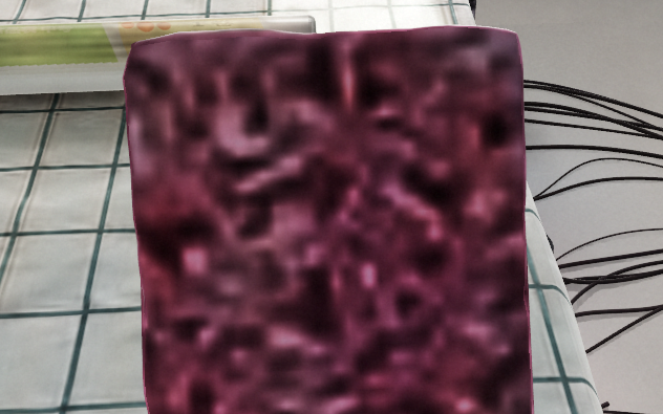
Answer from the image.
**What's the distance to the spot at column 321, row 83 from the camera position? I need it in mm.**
That's 136mm.

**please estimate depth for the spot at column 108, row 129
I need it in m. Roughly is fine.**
Depth: 0.47m.

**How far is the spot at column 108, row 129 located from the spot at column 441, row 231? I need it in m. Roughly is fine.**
I'd say 0.36m.

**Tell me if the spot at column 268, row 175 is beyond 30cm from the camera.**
no

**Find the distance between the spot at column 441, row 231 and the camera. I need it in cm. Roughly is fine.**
About 14cm from the camera.

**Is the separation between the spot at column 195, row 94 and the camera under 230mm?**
yes

